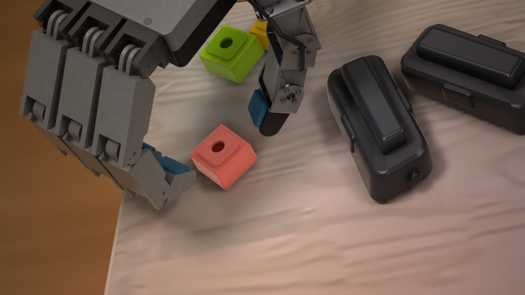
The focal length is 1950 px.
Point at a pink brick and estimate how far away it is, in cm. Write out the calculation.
Position in the image: (227, 155)
Endpoints: (205, 174), (242, 138)
Size in pixels = √((242 − 205)² + (174 − 138)²) = 52 px
True size ≈ 3.8 cm
Distance = focal length × true size / size in pixels = 1950 × 3.8 / 52 = 142.5 cm
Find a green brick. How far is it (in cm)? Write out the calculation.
Position in the image: (229, 60)
Endpoints: (215, 74), (248, 32)
Size in pixels = √((248 − 215)² + (74 − 32)²) = 53 px
True size ≈ 3.8 cm
Distance = focal length × true size / size in pixels = 1950 × 3.8 / 53 = 139.8 cm
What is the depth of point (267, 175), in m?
1.34
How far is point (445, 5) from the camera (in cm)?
138.0
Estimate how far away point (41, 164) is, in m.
2.46
